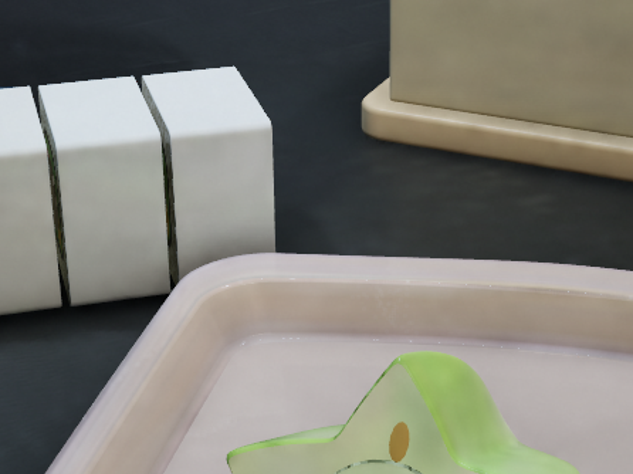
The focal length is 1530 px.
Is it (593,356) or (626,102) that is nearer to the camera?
(593,356)

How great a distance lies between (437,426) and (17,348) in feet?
0.422

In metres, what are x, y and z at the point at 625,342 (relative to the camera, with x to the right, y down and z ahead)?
(0.059, 0.020, 0.295)

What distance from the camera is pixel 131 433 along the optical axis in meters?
0.260

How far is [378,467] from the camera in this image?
206 millimetres

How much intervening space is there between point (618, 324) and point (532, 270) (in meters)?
0.021

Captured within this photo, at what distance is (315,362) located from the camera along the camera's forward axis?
29.5 centimetres

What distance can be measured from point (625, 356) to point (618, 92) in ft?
0.322

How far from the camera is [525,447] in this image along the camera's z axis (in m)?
0.231

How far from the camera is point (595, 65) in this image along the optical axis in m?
0.372

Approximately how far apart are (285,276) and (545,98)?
0.350ft

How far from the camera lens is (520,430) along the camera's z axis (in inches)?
10.74

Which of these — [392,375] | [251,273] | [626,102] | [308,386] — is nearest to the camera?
[392,375]

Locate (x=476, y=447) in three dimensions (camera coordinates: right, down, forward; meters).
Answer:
(0.022, 0.030, 0.215)

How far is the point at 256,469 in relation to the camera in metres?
0.214

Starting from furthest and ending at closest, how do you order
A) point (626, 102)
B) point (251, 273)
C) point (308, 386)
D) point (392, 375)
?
point (626, 102)
point (251, 273)
point (308, 386)
point (392, 375)

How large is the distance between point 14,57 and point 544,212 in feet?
0.612

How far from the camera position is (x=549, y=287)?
11.82 inches

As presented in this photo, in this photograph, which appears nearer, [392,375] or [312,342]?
[392,375]

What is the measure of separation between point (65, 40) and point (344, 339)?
0.698ft

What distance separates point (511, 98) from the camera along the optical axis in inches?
15.17

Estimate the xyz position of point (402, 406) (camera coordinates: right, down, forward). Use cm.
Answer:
(1.1, 2.3, 20.5)

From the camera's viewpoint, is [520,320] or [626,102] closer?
[520,320]
